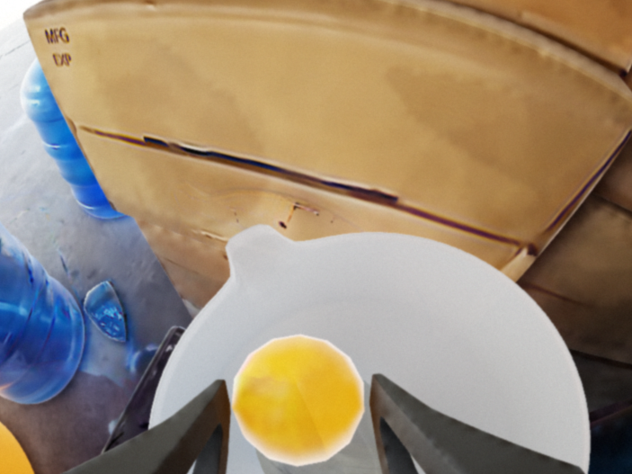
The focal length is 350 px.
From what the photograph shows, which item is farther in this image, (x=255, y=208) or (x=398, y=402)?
(x=255, y=208)

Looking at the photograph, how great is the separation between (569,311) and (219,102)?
267mm

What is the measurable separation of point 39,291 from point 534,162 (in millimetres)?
608

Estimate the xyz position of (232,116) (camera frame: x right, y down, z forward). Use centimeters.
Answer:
(-3.7, -5.4, 14.6)

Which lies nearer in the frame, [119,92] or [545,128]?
[545,128]

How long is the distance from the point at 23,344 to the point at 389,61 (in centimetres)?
56.8

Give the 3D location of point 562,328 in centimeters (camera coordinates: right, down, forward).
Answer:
(19.9, 7.4, 22.6)

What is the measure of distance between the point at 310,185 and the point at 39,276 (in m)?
0.526

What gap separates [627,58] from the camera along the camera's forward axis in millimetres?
84

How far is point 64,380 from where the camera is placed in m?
0.463

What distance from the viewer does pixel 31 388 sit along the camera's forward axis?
1.329ft

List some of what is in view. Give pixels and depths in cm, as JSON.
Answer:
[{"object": "blue plastic scrap", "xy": [109, 316], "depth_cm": 54.5}, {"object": "orange rod", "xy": [305, 424], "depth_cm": 8.9}]

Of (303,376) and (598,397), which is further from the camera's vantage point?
(598,397)

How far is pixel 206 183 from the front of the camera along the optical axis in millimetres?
192

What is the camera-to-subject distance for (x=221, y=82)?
0.132m

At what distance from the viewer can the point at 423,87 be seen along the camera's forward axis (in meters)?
0.109

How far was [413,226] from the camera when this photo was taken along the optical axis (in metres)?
0.164

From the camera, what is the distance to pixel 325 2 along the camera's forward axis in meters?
0.095
